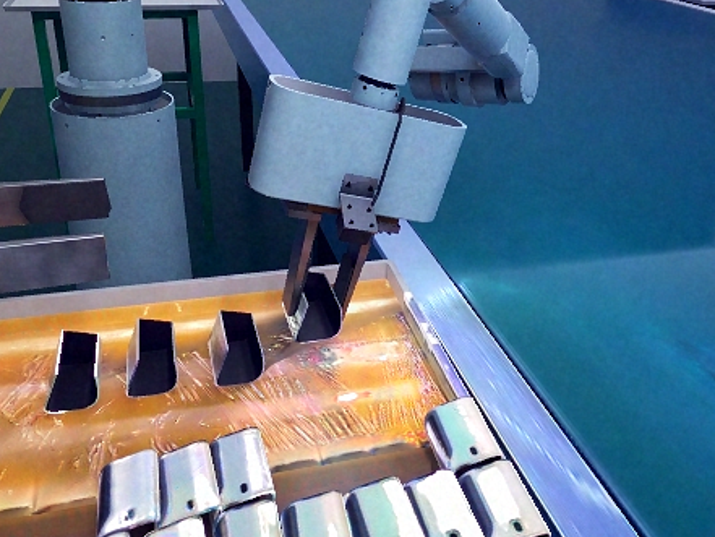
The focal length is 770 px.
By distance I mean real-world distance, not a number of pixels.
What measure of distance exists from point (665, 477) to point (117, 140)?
0.77 metres

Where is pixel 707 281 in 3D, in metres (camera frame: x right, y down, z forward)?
(0.383, 0.014, 0.822)

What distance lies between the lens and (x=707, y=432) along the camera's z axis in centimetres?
59.8

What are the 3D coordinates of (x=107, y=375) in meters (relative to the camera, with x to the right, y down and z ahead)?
(-0.206, 0.088, 0.644)

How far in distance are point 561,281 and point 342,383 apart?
0.998ft

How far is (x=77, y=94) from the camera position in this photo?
0.99m

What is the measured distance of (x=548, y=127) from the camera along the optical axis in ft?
4.32

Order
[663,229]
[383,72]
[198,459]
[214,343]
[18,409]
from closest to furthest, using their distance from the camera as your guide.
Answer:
[198,459] → [383,72] → [18,409] → [214,343] → [663,229]

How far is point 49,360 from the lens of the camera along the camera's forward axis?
2.170 feet

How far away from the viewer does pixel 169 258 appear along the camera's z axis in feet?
3.68

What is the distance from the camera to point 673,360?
686mm

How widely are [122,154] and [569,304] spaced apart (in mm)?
609

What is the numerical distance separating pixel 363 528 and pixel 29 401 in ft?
1.00

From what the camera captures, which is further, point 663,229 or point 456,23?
point 663,229

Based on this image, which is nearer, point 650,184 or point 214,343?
point 214,343

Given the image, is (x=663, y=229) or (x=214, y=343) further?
(x=663, y=229)

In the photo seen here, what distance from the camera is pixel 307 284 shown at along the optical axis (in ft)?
2.23

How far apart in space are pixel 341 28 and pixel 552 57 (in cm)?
59.8

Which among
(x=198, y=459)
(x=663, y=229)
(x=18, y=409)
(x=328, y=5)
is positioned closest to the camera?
(x=198, y=459)

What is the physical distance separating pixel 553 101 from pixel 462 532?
116.9 cm

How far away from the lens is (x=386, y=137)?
575 millimetres

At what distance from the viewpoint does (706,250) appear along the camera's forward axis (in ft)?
2.92

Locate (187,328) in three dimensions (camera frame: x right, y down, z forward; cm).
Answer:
(-15.5, 5.5, 70.9)
